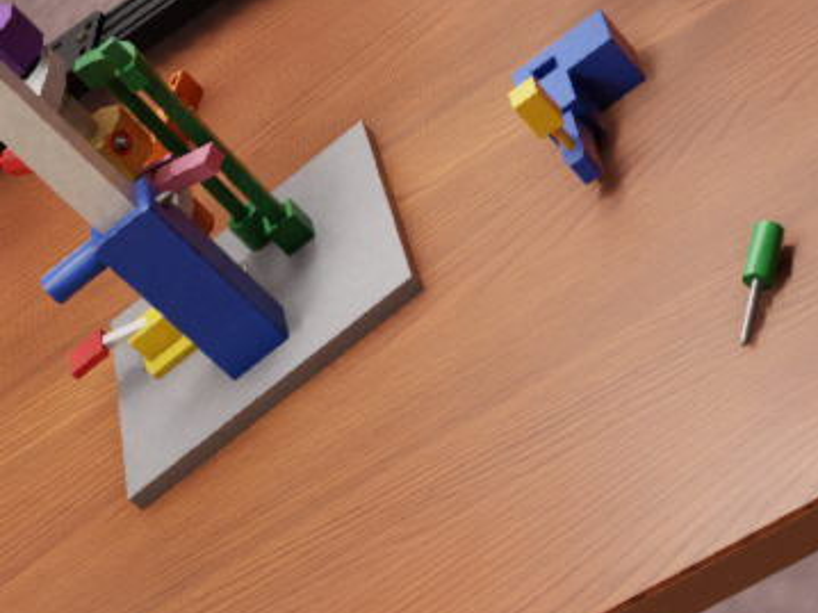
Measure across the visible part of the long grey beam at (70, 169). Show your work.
Physical span ≈ 9.2 cm
Endpoints: (18, 75), (105, 232)
Span in pixels = √((105 − 18)² + (232 − 75)²) = 179 px
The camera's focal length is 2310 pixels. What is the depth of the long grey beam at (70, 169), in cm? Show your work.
Depth = focal length × physical span / span in pixels = 2310 × 9.2 / 179 = 118.7 cm
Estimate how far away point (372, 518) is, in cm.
111.6
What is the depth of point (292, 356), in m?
1.241
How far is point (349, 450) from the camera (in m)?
1.169
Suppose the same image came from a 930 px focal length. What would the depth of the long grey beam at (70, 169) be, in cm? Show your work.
Depth = focal length × physical span / span in pixels = 930 × 9.2 / 179 = 47.8 cm
